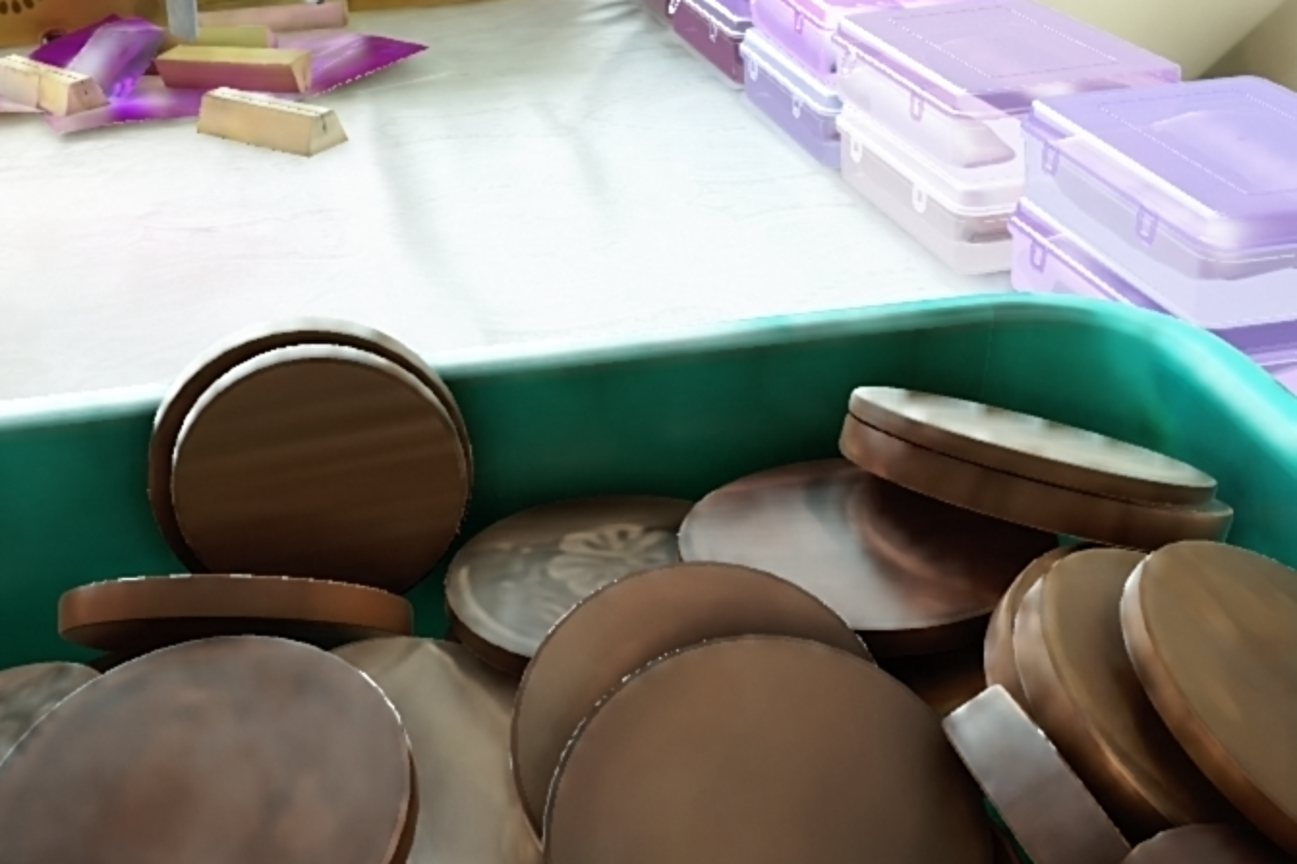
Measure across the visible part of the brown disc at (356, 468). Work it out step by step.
Physical span ≈ 6.5 cm
Edges: (175, 447), (467, 481)
Apparent span = sqrt((467 - 175)^2 + (481 - 447)^2) = 294 px
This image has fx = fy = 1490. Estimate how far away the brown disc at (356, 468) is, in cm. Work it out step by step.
Depth = focal length * physical span / apparent span = 1490 * 6.5 / 294 = 32.9 cm
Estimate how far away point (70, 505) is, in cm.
34.8
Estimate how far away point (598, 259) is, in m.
0.682
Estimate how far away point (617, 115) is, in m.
0.865
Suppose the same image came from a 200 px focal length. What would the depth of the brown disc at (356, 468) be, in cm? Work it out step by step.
Depth = focal length * physical span / apparent span = 200 * 6.5 / 294 = 4.4 cm
